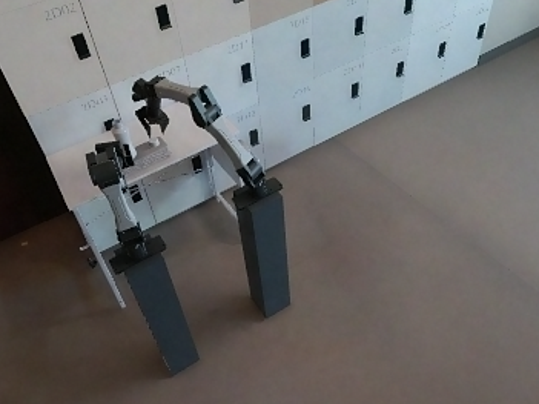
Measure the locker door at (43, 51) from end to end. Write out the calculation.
Physical span ≈ 42.6 cm
Endpoints: (26, 6), (63, 102)
Span in the image = √((63 - 26)² + (102 - 6)²) = 103 px
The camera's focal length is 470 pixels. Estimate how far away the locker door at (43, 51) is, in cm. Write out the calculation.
Distance = focal length × physical span / span in the image = 470 × 42.6 / 103 = 194.4 cm
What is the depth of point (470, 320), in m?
2.116
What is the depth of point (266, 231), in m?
1.852
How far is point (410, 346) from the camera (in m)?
2.063
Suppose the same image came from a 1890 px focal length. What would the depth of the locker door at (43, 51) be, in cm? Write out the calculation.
Distance = focal length × physical span / span in the image = 1890 × 42.6 / 103 = 781.7 cm
